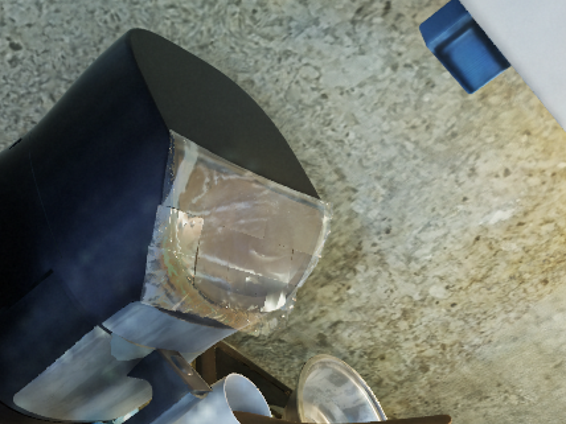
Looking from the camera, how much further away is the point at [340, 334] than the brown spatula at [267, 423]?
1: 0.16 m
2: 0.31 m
2
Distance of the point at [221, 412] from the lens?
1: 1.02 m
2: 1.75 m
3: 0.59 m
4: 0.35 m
1
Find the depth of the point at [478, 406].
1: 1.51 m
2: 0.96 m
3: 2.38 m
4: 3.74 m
1
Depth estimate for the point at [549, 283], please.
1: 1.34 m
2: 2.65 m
1
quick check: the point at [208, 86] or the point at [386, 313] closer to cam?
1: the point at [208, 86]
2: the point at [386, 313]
1
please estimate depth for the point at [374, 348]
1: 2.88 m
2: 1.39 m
2
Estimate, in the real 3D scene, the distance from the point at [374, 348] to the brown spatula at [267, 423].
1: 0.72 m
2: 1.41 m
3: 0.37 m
3
